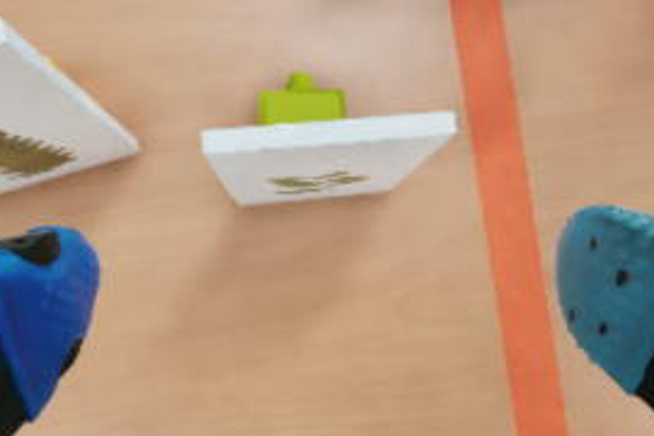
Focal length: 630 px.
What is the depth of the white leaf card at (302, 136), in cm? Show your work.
Real size: about 6.0 cm
Endpoints: (201, 146), (455, 121)
Apparent size = sqrt((455 - 201)^2 + (146 - 121)^2) = 255 px
Distance = focal length * real size / apparent size = 630 * 6.0 / 255 = 14.8 cm
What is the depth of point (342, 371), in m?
0.247
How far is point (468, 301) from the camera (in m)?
0.248
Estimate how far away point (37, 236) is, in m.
0.100
